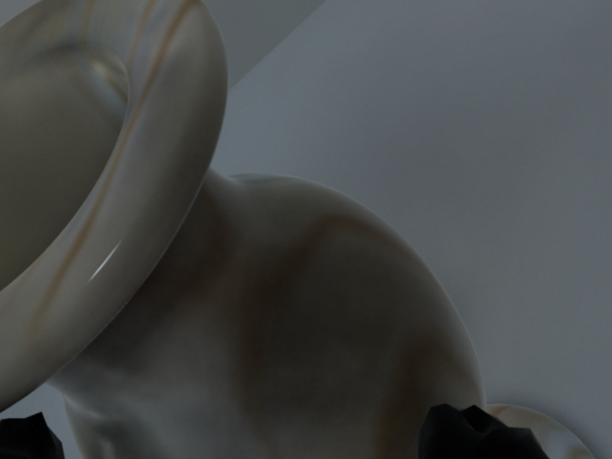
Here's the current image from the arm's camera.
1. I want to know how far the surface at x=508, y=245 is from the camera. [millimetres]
295 mm
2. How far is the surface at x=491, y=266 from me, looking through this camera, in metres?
0.295 m
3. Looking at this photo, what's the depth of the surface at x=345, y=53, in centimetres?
41.3 cm
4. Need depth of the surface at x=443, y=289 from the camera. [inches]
5.9 in
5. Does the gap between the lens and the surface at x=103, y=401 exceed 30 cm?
No
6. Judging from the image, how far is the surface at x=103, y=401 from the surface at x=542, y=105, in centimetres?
25.6 cm
